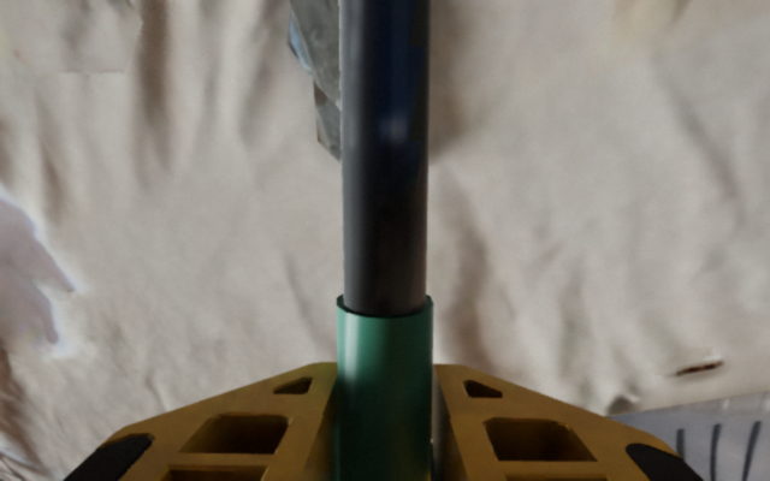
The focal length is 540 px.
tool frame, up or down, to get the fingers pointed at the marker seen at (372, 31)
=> Up
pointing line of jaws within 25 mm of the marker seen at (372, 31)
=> No
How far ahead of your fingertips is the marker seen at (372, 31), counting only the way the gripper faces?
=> About 5 mm
